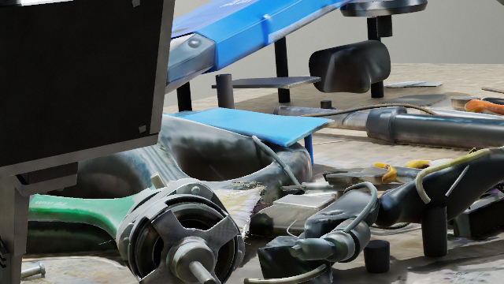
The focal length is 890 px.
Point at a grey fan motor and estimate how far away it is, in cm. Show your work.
Location: (157, 251)
Edge pixels: (133, 200), (227, 280)
Span in the image = √((227 − 133)² + (280 − 200)²) = 123 px
Real span ≈ 8.6 cm
Distance from the camera = focal length × real span ÷ span in the image = 890 × 8.6 ÷ 123 = 62.2 cm
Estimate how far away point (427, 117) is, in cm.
105.6
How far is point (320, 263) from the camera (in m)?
0.620
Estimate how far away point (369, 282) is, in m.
0.633
